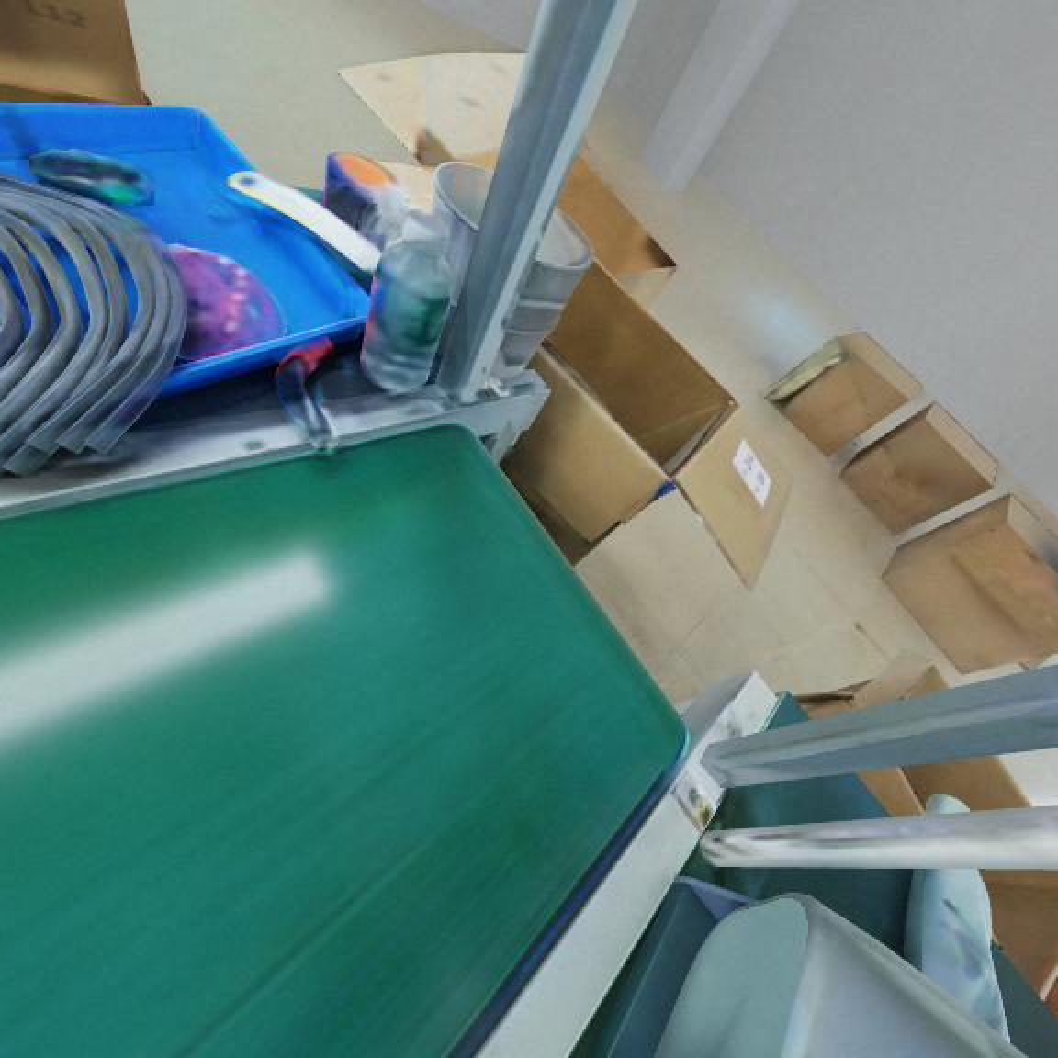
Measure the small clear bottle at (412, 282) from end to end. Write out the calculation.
Actual size: about 15.6 cm
Edges: (395, 392), (424, 211)
Apparent size = sqrt((424 - 395)^2 + (392 - 211)^2) = 183 px
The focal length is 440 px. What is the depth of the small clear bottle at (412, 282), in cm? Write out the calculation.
Depth = focal length * actual size / apparent size = 440 * 15.6 / 183 = 37.5 cm
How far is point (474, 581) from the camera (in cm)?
39.3
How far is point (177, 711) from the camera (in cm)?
26.1
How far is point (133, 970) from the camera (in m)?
0.21
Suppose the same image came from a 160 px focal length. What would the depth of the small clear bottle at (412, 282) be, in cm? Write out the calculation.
Depth = focal length * actual size / apparent size = 160 * 15.6 / 183 = 13.6 cm
